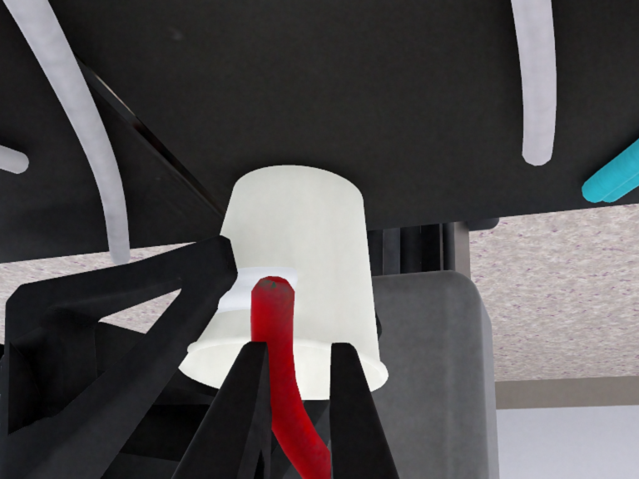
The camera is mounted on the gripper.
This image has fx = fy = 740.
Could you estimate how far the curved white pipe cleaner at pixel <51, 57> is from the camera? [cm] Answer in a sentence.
The curved white pipe cleaner at pixel <51, 57> lies at roughly 15.0 cm from the camera.

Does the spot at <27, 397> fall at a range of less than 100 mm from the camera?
Nope.

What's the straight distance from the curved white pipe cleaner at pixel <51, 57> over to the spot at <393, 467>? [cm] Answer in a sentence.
Measured in 3D, the distance from the curved white pipe cleaner at pixel <51, 57> to the spot at <393, 467> is 11.0 cm.

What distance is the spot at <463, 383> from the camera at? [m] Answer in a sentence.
Along the camera's viewing axis, the spot at <463, 383> is 0.430 m out.

